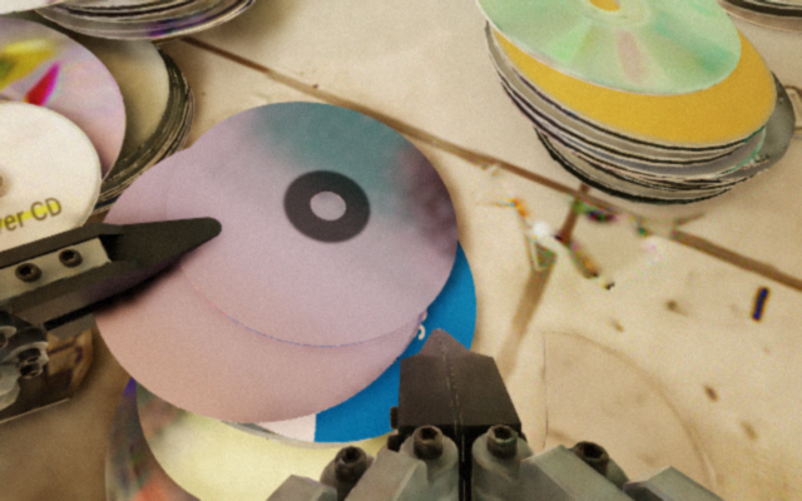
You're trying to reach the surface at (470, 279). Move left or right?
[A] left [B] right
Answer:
[B] right
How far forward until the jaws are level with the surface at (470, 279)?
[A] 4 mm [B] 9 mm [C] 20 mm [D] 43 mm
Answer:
[D] 43 mm
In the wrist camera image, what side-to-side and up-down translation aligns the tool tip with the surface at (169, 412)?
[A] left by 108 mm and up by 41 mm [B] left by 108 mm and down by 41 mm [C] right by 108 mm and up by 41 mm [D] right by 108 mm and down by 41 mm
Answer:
[B] left by 108 mm and down by 41 mm
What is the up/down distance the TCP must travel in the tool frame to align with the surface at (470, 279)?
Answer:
up by 7 mm
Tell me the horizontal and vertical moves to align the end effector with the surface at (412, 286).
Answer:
left by 9 mm and up by 10 mm
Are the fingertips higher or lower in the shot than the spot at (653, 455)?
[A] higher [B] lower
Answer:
[A] higher
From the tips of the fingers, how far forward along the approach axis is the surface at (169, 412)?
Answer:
10 mm
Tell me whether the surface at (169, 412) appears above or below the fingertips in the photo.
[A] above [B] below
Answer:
[B] below
